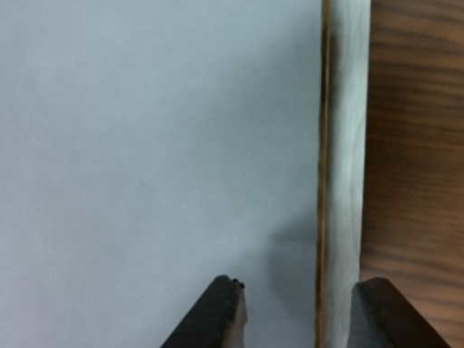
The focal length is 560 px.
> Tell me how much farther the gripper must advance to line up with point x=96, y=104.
2.6 centimetres
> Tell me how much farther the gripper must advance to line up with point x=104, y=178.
2.3 centimetres
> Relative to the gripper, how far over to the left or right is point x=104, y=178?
3.9 centimetres to the left
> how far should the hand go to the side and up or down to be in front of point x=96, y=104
4.0 centimetres to the left and 2.6 centimetres up
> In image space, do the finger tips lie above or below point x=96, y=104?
Below
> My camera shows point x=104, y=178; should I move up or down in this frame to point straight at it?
Up
